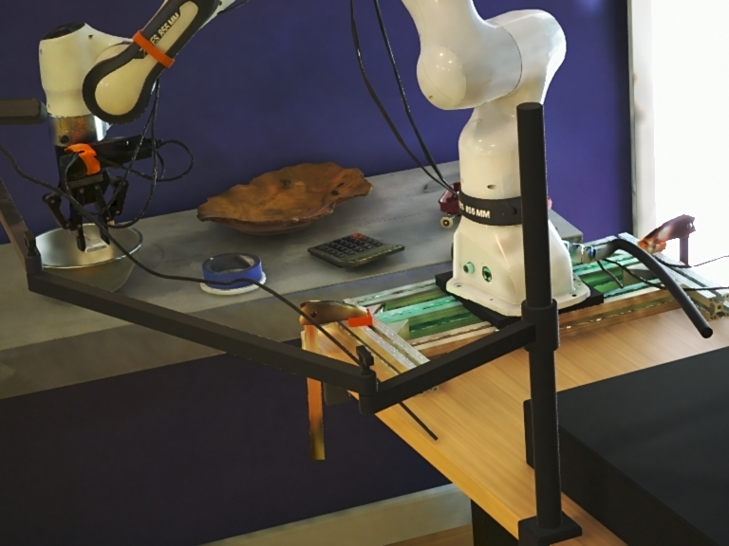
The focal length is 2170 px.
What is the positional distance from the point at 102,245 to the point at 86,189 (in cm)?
9.8

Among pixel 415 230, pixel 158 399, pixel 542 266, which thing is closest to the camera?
pixel 542 266

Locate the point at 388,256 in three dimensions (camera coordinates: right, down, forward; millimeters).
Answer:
(39, -27, 3521)

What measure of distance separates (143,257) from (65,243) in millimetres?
137

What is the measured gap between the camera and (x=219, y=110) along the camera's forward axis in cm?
376.8

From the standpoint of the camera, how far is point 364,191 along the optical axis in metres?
3.677

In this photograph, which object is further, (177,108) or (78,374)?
(177,108)

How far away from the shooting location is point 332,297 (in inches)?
135.53

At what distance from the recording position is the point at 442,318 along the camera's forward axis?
3.151 metres

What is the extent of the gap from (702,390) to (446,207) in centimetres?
98.6

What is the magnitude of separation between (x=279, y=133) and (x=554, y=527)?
55.96 inches

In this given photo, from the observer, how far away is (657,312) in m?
3.162

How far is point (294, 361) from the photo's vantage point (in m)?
2.370

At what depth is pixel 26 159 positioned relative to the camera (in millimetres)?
3674

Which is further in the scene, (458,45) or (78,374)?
(78,374)

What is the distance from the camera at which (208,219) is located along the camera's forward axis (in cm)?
361.2

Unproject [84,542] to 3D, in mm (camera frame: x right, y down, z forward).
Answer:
(-511, 492, 3963)
